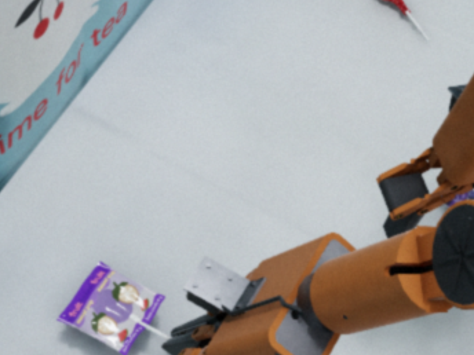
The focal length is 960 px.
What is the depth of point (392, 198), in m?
0.638
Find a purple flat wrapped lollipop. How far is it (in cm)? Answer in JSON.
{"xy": [121, 297], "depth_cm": 72.9}
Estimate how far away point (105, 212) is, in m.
0.799
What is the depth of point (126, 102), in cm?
84.8
